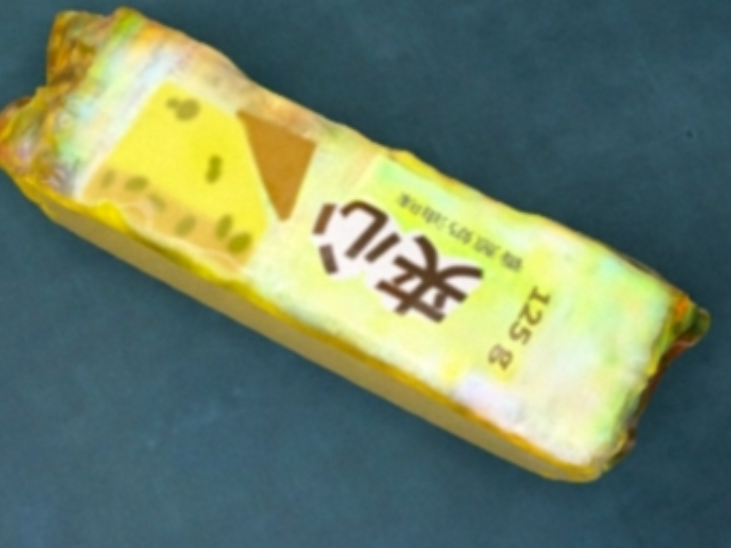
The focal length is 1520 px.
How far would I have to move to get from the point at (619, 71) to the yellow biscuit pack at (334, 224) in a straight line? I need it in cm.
12.7cm
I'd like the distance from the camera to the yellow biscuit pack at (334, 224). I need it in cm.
Close to 41.7cm.
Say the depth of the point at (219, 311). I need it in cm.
Its depth is about 45.7cm.
